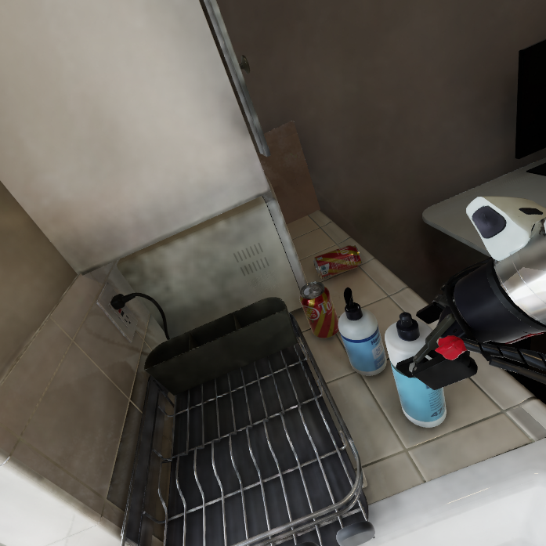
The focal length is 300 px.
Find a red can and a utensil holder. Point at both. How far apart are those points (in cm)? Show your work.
Red can: pixel (327, 323), depth ≈ 65.3 cm
Utensil holder: pixel (229, 340), depth ≈ 58.4 cm
Offset in the image plane ≈ 20.5 cm
Depth offset = 65.3 − 58.4 = 6.9 cm
Straight-line distance = √(offset in the image plane² + depth offset²) = √(20.5² + 6.9²) = 21.6 cm
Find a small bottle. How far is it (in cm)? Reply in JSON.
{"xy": [374, 360], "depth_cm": 54.4}
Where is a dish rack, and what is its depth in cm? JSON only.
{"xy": [289, 512], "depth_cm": 39.8}
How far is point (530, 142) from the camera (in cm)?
112.1
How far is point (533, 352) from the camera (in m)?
0.248
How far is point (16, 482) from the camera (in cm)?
31.6
